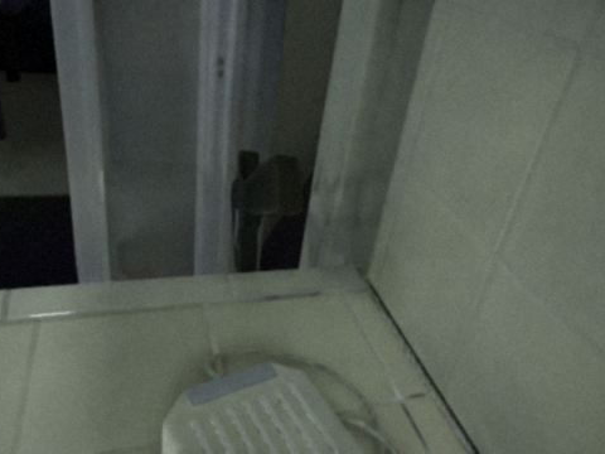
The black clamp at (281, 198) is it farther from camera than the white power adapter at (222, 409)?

yes

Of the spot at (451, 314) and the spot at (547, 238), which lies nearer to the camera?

the spot at (547, 238)

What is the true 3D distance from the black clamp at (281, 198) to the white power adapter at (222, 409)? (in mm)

134 millimetres

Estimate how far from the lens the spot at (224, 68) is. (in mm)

1188 millimetres

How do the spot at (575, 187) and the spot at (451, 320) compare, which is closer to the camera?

the spot at (575, 187)

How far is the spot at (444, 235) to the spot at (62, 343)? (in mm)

254 millimetres

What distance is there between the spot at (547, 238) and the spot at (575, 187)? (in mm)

29 millimetres

